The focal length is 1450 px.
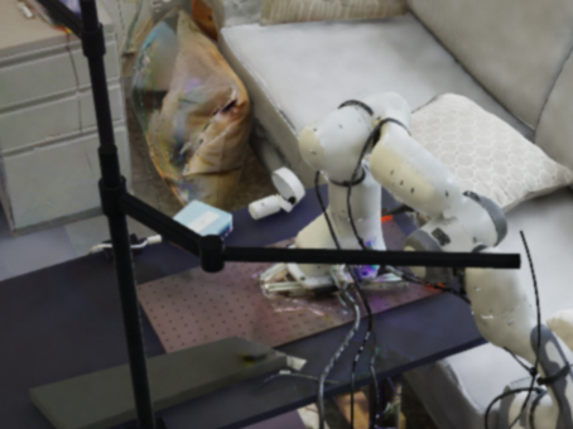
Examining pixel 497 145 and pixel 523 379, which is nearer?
pixel 523 379

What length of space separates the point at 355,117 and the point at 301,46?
1604mm

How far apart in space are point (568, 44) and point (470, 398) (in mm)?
1163

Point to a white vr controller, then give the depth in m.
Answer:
(284, 181), 3.333 m

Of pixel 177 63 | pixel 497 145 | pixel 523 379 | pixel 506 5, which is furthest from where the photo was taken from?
pixel 177 63

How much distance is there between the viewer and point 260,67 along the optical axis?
173.52 inches

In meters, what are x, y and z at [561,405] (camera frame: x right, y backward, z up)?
(0.523, -2.763, -0.364)

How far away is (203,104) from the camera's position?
4.356 m

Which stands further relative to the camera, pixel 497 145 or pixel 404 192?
pixel 497 145

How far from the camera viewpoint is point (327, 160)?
9.530 ft

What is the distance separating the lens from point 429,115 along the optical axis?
3.982 metres

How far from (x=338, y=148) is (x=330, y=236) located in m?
0.259

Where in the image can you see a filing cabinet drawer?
[27,81]

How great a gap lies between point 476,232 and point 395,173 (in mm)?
193

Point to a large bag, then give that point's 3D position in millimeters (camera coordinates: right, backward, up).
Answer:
[183,126], at (-311, -4395, 266)

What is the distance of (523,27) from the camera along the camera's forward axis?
4132 mm

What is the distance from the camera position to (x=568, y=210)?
3897 mm

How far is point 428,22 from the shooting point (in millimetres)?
4582

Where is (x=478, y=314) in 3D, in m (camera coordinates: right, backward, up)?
(0.367, -2.766, -0.191)

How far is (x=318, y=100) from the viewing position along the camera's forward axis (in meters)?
4.248
